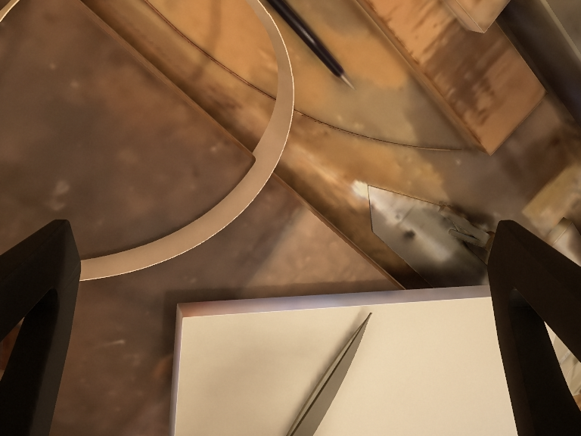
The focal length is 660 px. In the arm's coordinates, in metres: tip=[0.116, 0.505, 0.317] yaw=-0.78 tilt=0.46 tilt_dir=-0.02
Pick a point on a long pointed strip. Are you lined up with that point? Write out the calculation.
Long pointed strip: pixel (318, 407)
Spot straight below the gripper: (133, 63)
Error right in the image ~ 0.098 m
Error up in the image ~ -0.232 m
Image right, in the arm's axes = (cos(yaw), sin(yaw)) = (cos(-0.78), sin(-0.78)) = (0.711, -0.703)
Image up, in the arm's axes = (-sin(yaw), cos(yaw)) = (0.703, 0.711)
Move = error right * image right + error up * image up = 0.098 * (0.711, -0.703) + (-0.232) * (0.703, 0.711) = (-0.093, -0.234) m
Target = tip + move = (0.116, 0.505) + (-0.093, -0.234) = (0.023, 0.271) m
Length of the move = sqrt((-0.093)**2 + (-0.234)**2) = 0.252 m
Lined up (within 0.02 m)? 0.252 >= 0.02, so no
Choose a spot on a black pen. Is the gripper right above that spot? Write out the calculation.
Black pen: pixel (293, 21)
Spot straight below the gripper: (133, 63)
Error right in the image ~ 0.110 m
Error up in the image ~ 0.011 m
Image right, in the arm's axes = (cos(yaw), sin(yaw)) = (cos(-0.78), sin(-0.78)) = (0.711, -0.703)
Image up, in the arm's axes = (-sin(yaw), cos(yaw)) = (0.703, 0.711)
Move = error right * image right + error up * image up = 0.110 * (0.711, -0.703) + 0.011 * (0.703, 0.711) = (0.086, -0.070) m
Target = tip + move = (0.116, 0.505) + (0.086, -0.070) = (0.202, 0.435) m
Length of the move = sqrt(0.086**2 + (-0.070)**2) = 0.111 m
Lined up (within 0.02 m)? 0.111 >= 0.02, so no
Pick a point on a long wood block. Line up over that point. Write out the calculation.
Long wood block: pixel (471, 64)
Spot straight below the gripper: (133, 63)
Error right in the image ~ 0.242 m
Error up in the image ~ -0.023 m
Image right, in the arm's axes = (cos(yaw), sin(yaw)) = (cos(-0.78), sin(-0.78)) = (0.711, -0.703)
Image up, in the arm's axes = (-sin(yaw), cos(yaw)) = (0.703, 0.711)
Move = error right * image right + error up * image up = 0.242 * (0.711, -0.703) + (-0.023) * (0.703, 0.711) = (0.156, -0.186) m
Target = tip + move = (0.116, 0.505) + (0.156, -0.186) = (0.272, 0.319) m
Length of the move = sqrt(0.156**2 + (-0.186)**2) = 0.243 m
Lined up before moving (within 0.02 m)? 0.243 >= 0.02, so no
